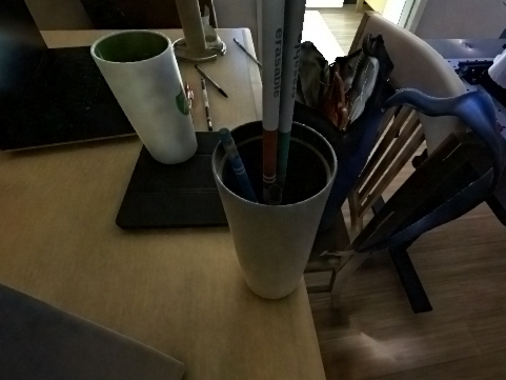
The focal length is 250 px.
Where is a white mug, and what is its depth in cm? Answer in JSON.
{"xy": [146, 86], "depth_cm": 28.4}
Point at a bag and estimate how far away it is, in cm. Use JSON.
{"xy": [331, 106], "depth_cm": 56.7}
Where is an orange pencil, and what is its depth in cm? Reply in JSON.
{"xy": [270, 86], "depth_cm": 10.4}
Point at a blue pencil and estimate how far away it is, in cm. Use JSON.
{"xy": [226, 144], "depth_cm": 15.6}
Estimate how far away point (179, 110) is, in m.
0.330
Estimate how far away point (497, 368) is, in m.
0.962
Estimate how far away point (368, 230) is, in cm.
51.2
